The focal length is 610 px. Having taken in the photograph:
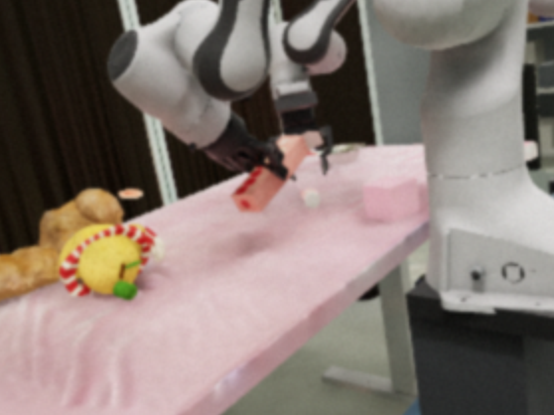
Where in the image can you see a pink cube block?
(390, 195)

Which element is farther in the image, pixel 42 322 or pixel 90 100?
pixel 90 100

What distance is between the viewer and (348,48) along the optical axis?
2.958 meters

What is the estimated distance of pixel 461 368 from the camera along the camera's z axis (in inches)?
27.73

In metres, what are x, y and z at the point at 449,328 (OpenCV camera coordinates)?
(0.202, 0.141, 0.699)

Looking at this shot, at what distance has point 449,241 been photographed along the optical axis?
664mm

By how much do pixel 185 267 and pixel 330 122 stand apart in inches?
80.30

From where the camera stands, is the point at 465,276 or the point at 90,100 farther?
the point at 90,100

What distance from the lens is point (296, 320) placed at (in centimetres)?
75.3

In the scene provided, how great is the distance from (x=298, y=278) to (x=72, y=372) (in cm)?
33.0

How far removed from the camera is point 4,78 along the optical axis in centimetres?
160.7

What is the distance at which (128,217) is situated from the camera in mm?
1869

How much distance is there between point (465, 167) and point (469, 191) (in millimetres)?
27

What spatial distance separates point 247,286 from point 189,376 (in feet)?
0.791

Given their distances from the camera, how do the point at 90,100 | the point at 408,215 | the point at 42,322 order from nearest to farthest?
1. the point at 42,322
2. the point at 408,215
3. the point at 90,100

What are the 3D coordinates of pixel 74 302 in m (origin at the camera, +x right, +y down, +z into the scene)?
(-0.314, 0.148, 0.950)

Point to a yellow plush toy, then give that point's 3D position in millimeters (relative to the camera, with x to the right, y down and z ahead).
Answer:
[92, 257], at (-277, 75, 920)

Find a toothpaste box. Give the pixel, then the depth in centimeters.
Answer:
(265, 187), 98.5 centimeters

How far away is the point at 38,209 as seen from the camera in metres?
1.688

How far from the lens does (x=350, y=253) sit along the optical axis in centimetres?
95.0
